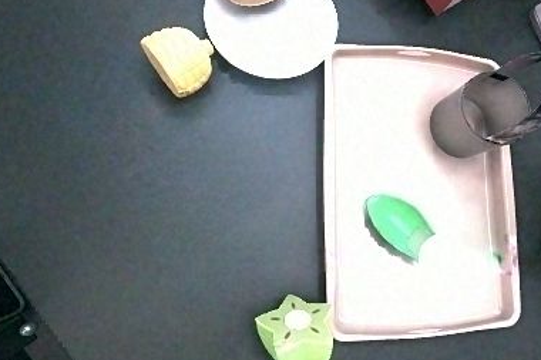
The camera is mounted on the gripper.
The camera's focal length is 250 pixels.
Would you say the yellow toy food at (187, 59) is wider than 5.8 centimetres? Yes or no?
no
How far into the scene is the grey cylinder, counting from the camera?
19.1 centimetres
